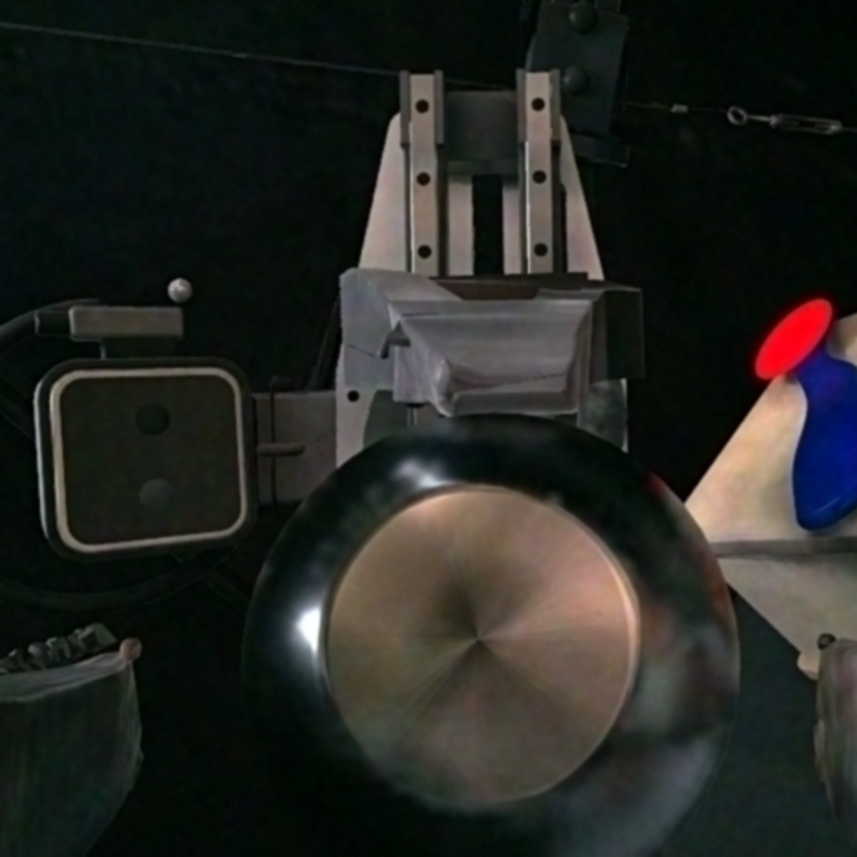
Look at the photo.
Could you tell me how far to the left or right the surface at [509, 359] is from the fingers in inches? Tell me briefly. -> Roughly 0.1 inches right for the surface at [509, 359].
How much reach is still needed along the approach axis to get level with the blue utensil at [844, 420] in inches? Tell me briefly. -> It's 9.6 inches.
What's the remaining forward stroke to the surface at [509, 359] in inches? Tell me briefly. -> 0.5 inches.
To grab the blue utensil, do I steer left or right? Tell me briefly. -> I'm going with right.
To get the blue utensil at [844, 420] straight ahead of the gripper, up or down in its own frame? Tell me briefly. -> Move the gripper down.
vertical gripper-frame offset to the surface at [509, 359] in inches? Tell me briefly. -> Roughly 1.2 inches up.
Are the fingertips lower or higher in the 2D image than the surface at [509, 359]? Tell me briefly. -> The fingertips are lower in the 2D image.
